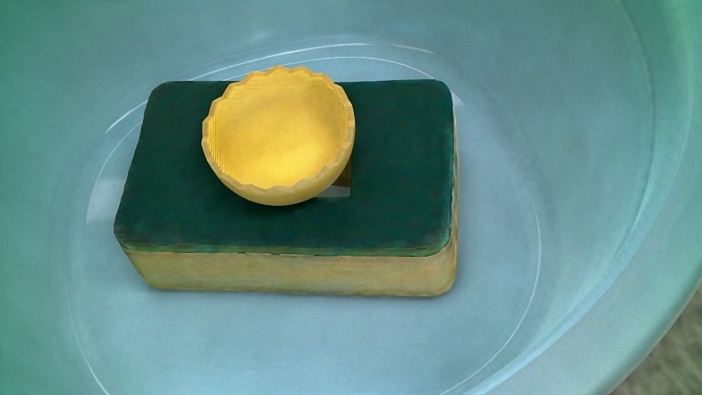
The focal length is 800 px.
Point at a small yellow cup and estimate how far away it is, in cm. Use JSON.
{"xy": [276, 144], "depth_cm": 26.8}
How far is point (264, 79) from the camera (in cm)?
26.4
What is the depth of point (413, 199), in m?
0.25
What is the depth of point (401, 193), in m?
0.25
